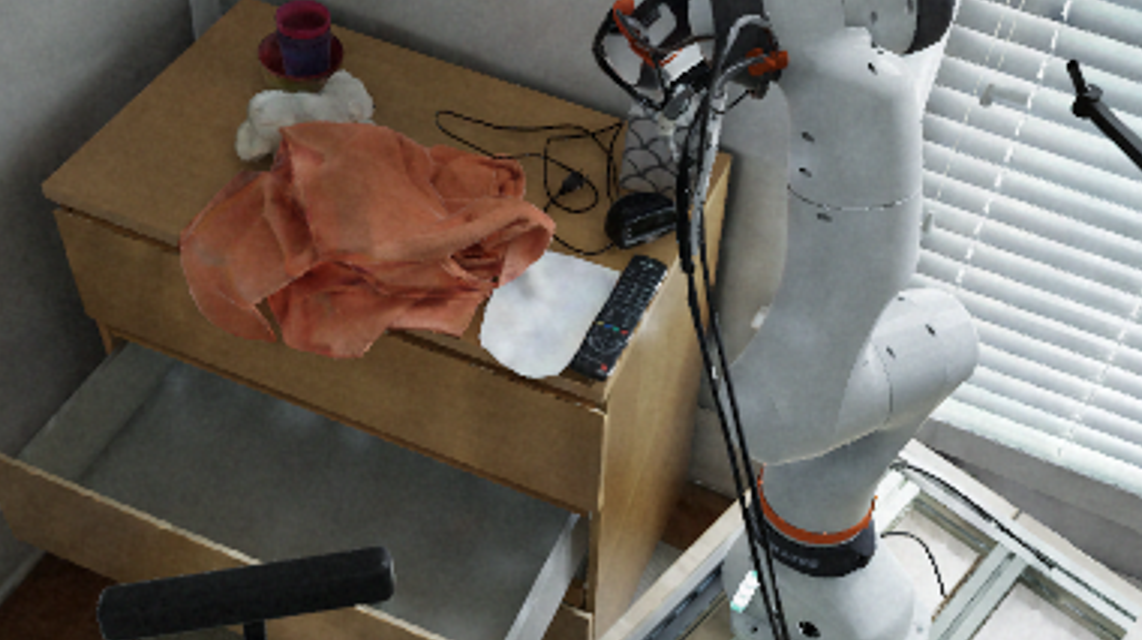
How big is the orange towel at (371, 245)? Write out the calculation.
Actual size ≈ 40.3 cm
Edges: (204, 208), (516, 277)
Apparent size = √((516 - 204)² + (277 - 208)²) = 320 px
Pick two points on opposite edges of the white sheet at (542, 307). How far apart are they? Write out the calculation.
Actual size ≈ 12.3 cm
Edges: (504, 285), (585, 332)
Apparent size = √((585 - 504)² + (332 - 285)²) = 94 px
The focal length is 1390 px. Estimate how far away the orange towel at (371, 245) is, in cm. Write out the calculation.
Distance = focal length · actual size / apparent size = 1390 · 40.3 / 320 = 175.1 cm
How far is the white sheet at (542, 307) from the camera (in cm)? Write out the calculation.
Distance = focal length · actual size / apparent size = 1390 · 12.3 / 94 = 181.9 cm
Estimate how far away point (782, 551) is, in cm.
135.9
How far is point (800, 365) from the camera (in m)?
1.159
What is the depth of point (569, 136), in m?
1.955
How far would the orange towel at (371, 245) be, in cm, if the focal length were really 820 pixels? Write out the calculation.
Distance = focal length · actual size / apparent size = 820 · 40.3 / 320 = 103.3 cm
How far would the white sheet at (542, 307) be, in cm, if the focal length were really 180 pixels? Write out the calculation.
Distance = focal length · actual size / apparent size = 180 · 12.3 / 94 = 23.6 cm
